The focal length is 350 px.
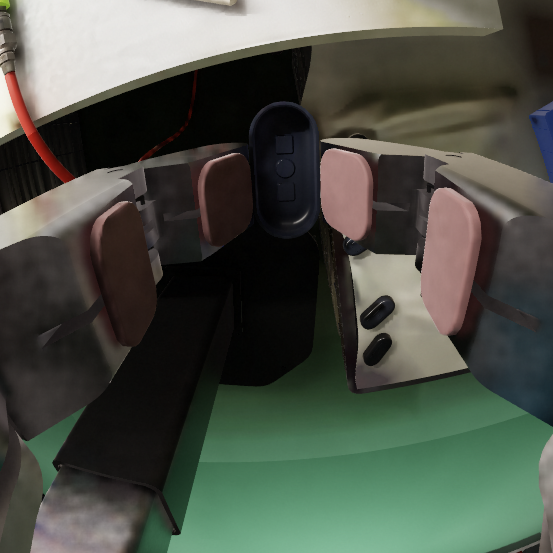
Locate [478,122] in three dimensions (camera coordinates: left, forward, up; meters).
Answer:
(-0.256, 0.362, 0.190)

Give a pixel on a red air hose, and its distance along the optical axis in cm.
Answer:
(29, 131), 18.5 cm

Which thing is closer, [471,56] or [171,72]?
[171,72]

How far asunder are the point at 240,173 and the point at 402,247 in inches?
2.45

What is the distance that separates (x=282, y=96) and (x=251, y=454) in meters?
1.415

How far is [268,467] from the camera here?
1.483 metres

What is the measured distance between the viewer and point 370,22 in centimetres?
16.2

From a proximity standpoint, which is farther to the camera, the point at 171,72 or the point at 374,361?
the point at 374,361

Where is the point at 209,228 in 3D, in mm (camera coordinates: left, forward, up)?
(22, 111, 15)

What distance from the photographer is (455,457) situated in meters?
1.447

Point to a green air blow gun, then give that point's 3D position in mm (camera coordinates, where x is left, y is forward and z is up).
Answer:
(0,17), at (191, 140, 177)

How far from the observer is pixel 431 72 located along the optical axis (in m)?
0.342

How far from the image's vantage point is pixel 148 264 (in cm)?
8.1

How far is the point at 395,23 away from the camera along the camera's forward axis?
16.1 cm

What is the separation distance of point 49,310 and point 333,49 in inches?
15.95

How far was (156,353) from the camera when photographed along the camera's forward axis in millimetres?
511

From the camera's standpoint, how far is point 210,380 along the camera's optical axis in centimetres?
56.1

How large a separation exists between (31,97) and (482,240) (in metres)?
0.273

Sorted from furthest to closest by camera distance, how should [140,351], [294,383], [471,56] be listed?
[294,383], [140,351], [471,56]

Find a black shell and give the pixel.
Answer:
(388, 303)
